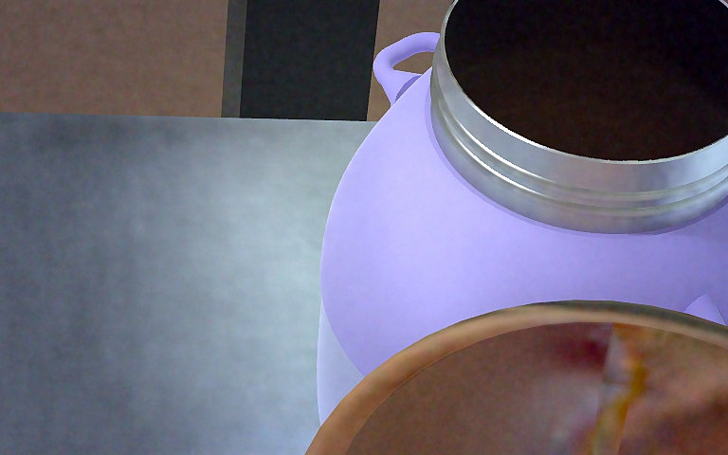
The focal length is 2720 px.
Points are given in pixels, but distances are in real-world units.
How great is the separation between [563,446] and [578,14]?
5.07 inches

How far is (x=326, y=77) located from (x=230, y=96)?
46 millimetres

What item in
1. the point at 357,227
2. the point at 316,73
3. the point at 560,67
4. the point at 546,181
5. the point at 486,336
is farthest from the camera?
the point at 316,73

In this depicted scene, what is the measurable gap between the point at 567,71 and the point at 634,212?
8.2cm

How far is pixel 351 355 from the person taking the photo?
22.97 inches

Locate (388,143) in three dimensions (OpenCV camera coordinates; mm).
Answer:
(5, -18, 578)

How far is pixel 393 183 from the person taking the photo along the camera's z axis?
1.869 feet

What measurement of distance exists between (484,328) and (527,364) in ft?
0.040

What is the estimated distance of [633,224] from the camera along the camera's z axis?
547 millimetres

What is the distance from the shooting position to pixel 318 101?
929 mm

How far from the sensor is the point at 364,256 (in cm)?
57.4

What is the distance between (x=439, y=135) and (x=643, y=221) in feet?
0.154

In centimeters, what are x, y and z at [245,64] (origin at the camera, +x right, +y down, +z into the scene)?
(-4.0, -5.5, 91.3)

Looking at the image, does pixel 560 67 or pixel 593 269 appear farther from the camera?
pixel 560 67

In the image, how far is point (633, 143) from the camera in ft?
2.087

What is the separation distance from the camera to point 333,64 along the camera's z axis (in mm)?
919

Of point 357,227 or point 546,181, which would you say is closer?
point 546,181

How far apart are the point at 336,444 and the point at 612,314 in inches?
2.48

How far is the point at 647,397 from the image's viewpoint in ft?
1.639

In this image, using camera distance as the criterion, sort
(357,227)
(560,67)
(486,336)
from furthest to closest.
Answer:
1. (560,67)
2. (357,227)
3. (486,336)

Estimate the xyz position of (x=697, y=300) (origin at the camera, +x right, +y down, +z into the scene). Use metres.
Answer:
(0.068, 0.015, 0.554)

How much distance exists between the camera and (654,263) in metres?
0.550

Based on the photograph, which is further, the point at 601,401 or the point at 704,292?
the point at 704,292
